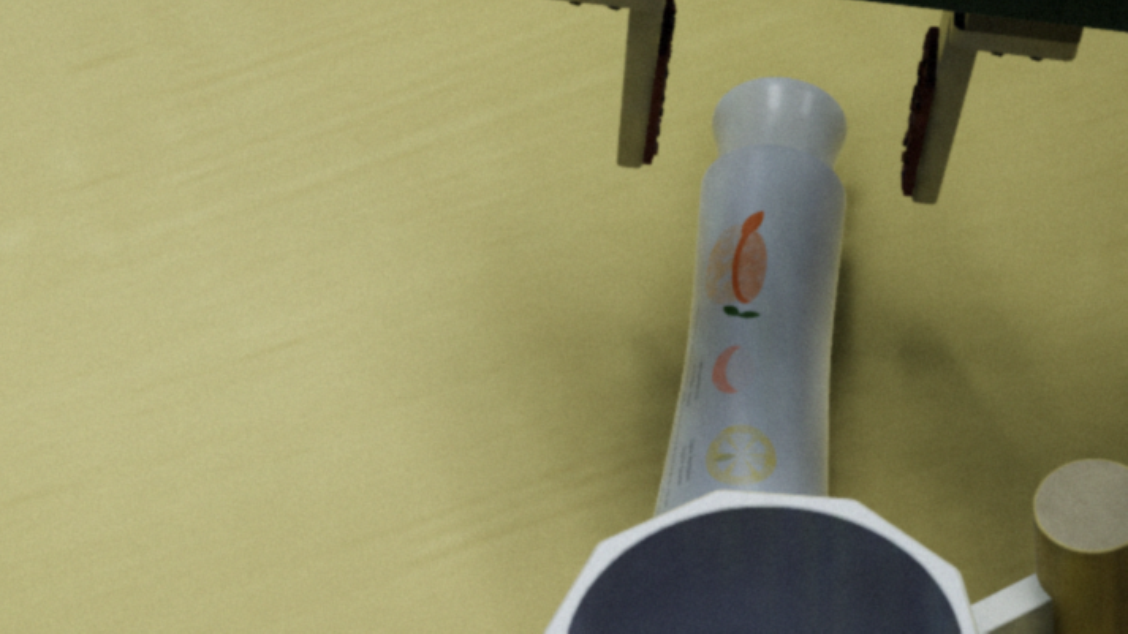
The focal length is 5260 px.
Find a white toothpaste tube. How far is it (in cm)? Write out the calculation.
Location: (744, 438)
Endpoints: (688, 328), (832, 337)
Span in the image = sqrt((832 - 688)**2 + (337 - 328)**2) = 144 px
Real span ~ 3.2 cm
Distance = focal length * real span / span in the image = 5260 * 3.2 / 144 = 116.9 cm
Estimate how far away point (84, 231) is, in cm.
122.2
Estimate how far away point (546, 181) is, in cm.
122.1
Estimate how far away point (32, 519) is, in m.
1.163
